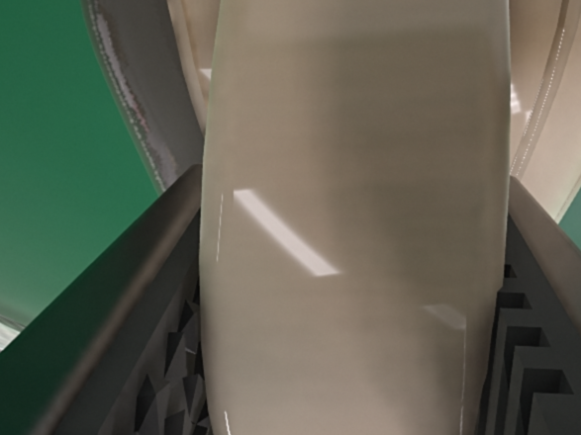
Estimate the true distance between pixel column 433, row 109 and pixel column 158, row 186. In cm, please. No need to be exact. Say it as you would aloud.

seven centimetres

Depth reading at pixel column 433, row 109 in cm? No need to be exact. Say it as you would aloud.

four centimetres

Guess how far pixel column 158, row 186 is from the lens. In cm, please. No need to be exact. Say it as you would aloud.

ten centimetres

Is distance camera to pixel column 273, row 344 smaller than 10 centimetres?

yes

